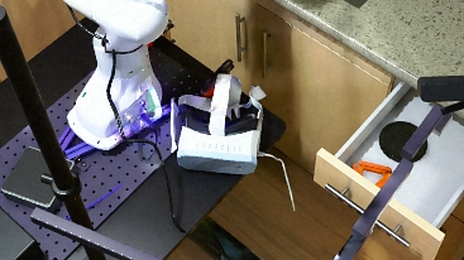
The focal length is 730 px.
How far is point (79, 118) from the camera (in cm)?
161.6
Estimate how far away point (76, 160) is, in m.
1.594
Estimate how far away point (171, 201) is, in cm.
150.4
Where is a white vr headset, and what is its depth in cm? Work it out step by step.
Position in the image: (238, 149)
Edge pixels: (214, 171), (225, 74)
Apparent span = sqrt((225 - 214)**2 + (171 - 74)**2) = 98 px
True span ~ 21.0 cm
Depth = focal length * true span / apparent span = 730 * 21.0 / 98 = 156.4 cm
